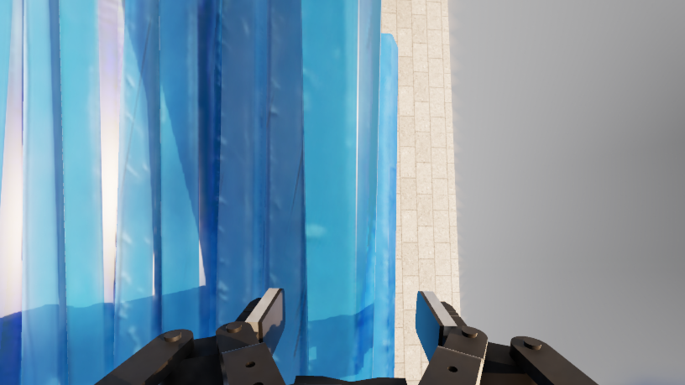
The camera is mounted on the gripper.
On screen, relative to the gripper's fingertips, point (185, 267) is higher.
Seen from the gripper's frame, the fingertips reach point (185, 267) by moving 0.097 metres to the left, 0.011 metres up and 0.028 metres forward.
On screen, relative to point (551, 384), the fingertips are higher.
